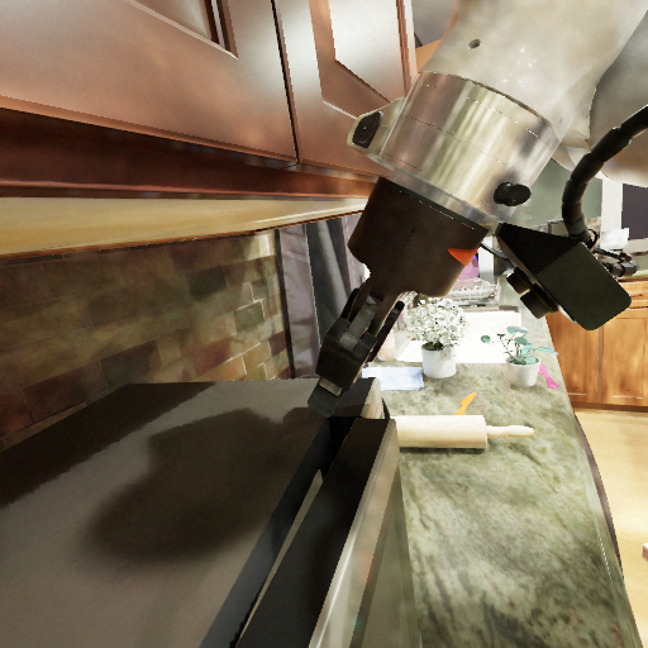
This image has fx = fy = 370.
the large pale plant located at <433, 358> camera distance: 42.4 inches.
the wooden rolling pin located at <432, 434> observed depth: 29.1 inches.
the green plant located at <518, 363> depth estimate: 38.3 inches.
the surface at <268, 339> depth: 35.3 inches.
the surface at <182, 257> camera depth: 26.6 inches.
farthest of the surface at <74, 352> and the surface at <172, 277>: The surface at <172, 277>.
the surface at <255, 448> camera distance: 11.6 inches.
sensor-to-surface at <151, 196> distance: 7.8 inches.
